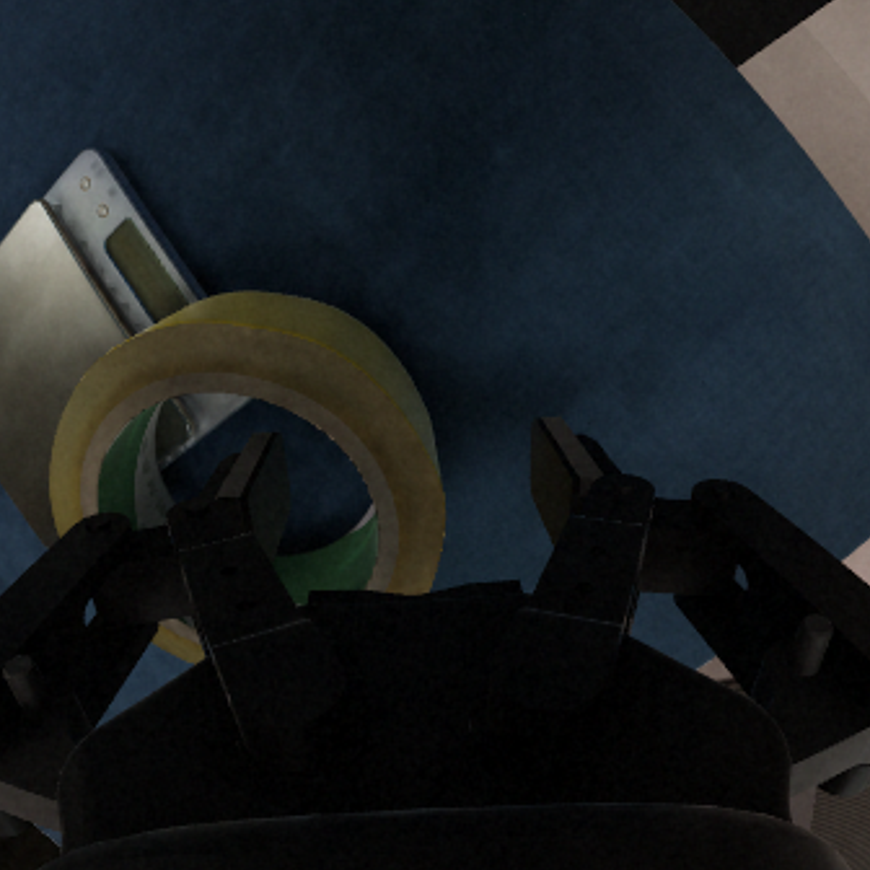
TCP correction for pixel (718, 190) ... 90 mm right, then 71 mm up.
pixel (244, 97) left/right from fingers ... 50 mm left.
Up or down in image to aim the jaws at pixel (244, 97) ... Up.
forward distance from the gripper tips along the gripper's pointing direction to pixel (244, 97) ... 55 mm.
